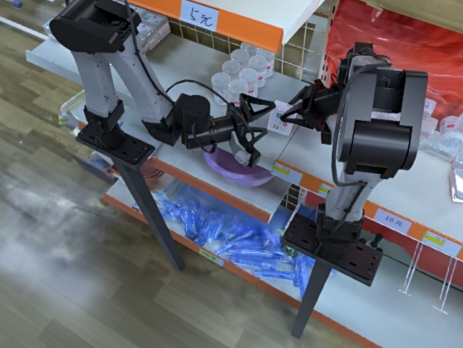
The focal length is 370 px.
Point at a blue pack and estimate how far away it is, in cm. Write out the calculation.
Pixel: (254, 261)
Edge pixels: (229, 259), (277, 266)
Apparent size = sqrt((277 - 229)^2 + (266 - 259)^2) = 49 px
Physical size ≈ 21.2 cm
Distance = focal length * physical size / apparent size = 370 * 21.2 / 49 = 160.1 cm
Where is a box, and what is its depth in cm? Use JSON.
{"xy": [434, 148], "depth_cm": 92.9}
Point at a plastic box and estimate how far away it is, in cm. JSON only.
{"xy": [276, 114], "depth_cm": 85.5}
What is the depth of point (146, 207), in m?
1.24
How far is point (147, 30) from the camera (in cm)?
116.3
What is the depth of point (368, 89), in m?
0.46
